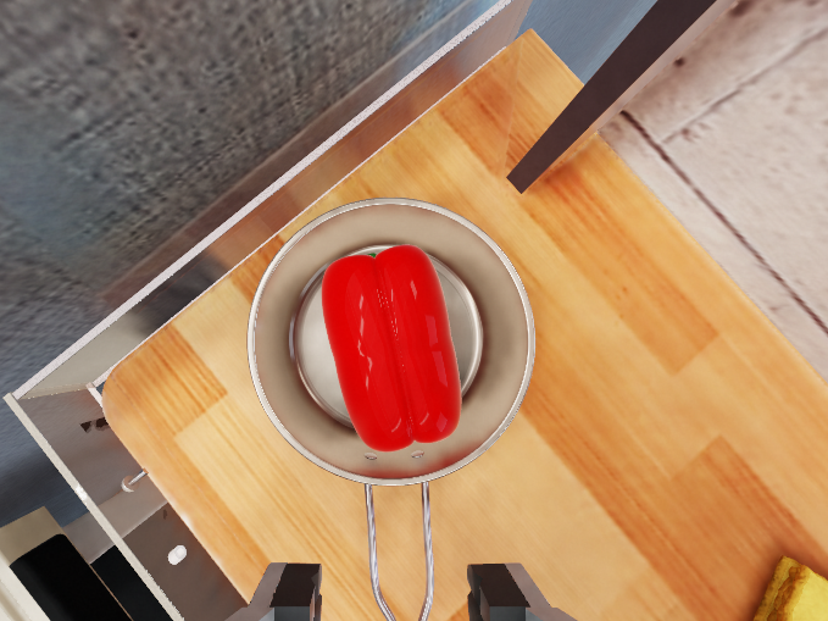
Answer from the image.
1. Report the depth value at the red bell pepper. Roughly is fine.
It's roughly 4 inches from the lens.
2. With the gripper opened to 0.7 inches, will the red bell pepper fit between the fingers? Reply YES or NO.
NO
